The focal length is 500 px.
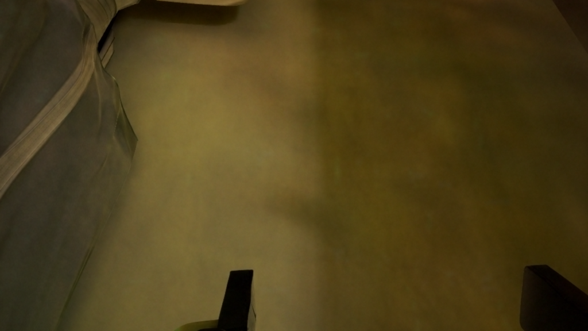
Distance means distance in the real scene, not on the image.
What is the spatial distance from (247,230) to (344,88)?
442mm

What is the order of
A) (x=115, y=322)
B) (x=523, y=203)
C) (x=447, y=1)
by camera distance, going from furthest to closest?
(x=447, y=1), (x=523, y=203), (x=115, y=322)

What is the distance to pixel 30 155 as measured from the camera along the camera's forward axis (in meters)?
0.580

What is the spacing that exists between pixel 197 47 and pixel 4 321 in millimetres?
746

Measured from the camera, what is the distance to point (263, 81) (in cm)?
109.3

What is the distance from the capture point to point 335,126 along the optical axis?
1030mm

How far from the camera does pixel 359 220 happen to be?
878 mm

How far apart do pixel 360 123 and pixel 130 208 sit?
492mm

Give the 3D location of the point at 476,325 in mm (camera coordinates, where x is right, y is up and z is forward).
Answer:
(284, -248, 775)

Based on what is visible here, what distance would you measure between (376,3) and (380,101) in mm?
413

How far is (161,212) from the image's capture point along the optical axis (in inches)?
32.86

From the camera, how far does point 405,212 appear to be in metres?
0.904

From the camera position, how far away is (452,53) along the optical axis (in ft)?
4.148

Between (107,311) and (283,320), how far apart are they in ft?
0.835

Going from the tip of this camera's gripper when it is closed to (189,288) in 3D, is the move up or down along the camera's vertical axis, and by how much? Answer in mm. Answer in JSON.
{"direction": "down", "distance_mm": 147}

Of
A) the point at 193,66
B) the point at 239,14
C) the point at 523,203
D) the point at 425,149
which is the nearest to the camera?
the point at 523,203

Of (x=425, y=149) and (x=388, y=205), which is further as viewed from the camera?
(x=425, y=149)

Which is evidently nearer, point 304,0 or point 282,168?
point 282,168

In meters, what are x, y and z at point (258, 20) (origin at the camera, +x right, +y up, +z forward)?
(-0.090, 0.361, 1.245)

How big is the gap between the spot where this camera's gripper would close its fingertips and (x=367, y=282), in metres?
0.651

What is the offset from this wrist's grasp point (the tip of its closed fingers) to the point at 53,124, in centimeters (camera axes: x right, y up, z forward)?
(-32.3, 8.9, 43.6)

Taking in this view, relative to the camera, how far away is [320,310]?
2.481 ft

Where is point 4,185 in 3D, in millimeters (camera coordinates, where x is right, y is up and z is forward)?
(-318, -22, 548)

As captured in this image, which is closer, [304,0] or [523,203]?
[523,203]

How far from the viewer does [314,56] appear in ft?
3.872

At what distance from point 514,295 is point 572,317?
0.766 m

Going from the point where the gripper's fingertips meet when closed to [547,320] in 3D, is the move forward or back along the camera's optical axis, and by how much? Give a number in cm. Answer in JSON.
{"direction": "back", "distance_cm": 2.8}
